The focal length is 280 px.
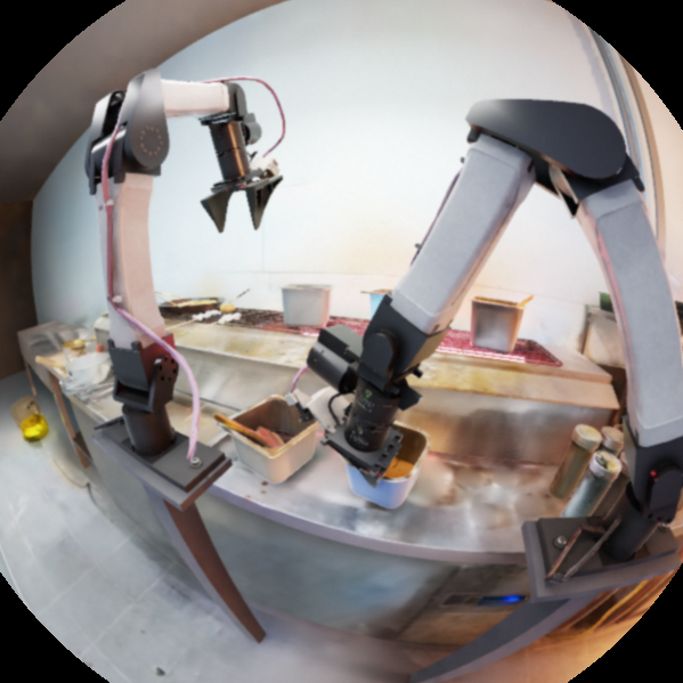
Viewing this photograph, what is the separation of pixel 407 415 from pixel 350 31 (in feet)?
4.395

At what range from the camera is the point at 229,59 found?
73.7cm

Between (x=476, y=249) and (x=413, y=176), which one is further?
(x=413, y=176)

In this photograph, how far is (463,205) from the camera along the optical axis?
198 millimetres

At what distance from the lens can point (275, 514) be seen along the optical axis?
0.417m

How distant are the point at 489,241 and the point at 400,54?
99.9 cm

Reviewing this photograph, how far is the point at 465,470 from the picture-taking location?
1.684 feet

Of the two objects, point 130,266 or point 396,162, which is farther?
point 396,162

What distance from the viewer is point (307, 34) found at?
0.628 meters

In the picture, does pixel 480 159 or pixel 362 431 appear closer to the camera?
pixel 480 159

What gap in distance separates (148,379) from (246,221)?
81.9cm

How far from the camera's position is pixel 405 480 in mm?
380

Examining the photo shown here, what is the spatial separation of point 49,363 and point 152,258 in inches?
27.83

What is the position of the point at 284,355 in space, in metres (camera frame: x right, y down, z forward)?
(-0.128, 0.031, 0.620)

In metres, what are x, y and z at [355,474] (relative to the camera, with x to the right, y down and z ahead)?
(0.023, 0.217, 0.421)

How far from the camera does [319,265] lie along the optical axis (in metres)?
0.886

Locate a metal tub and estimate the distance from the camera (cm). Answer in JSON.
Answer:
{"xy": [503, 316], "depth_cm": 51.1}

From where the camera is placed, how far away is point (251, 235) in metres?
0.926

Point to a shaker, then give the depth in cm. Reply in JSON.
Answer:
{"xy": [563, 474], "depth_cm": 38.0}
